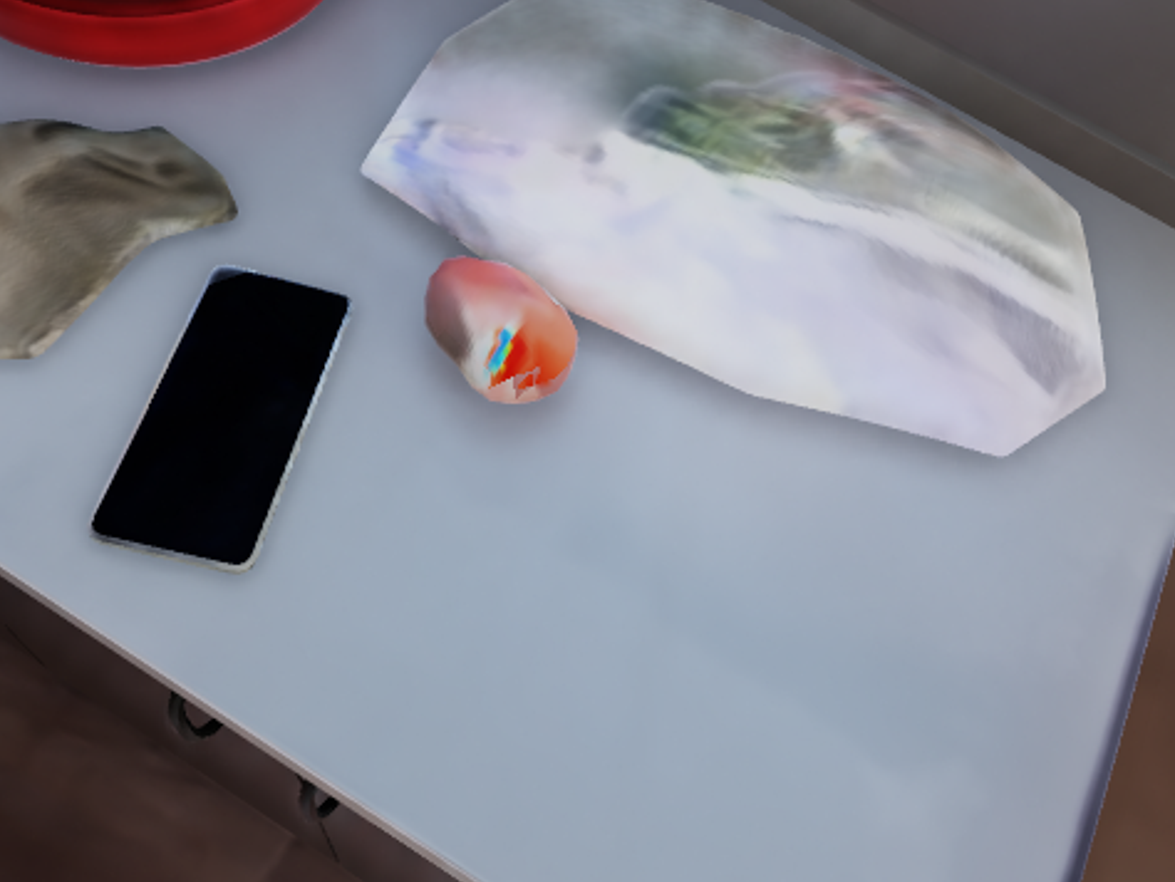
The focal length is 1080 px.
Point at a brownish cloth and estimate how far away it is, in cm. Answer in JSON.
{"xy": [11, 179], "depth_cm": 54.8}
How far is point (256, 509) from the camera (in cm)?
50.8
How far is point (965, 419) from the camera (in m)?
0.611
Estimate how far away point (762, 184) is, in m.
0.628
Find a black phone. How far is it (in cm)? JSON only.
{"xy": [249, 323], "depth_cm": 55.9}
